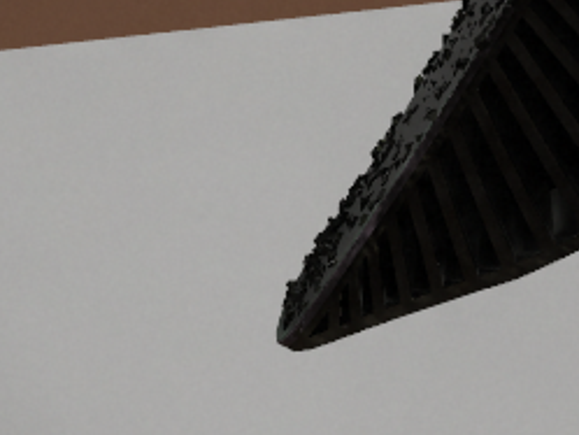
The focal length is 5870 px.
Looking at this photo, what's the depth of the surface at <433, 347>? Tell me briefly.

29.7 inches, roughly.

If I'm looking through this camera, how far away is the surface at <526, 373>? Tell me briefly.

The surface at <526, 373> sits about 29.4 inches away.

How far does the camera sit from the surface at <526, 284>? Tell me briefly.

Its depth is about 30.3 inches.

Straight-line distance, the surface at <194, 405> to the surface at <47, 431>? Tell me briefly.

Approximately 0.8 inches.

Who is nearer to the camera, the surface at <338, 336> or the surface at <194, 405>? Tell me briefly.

The surface at <338, 336> is in front.

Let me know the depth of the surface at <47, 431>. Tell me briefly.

The depth is 28.9 inches.

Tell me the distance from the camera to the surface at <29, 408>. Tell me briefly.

Approximately 29.1 inches.

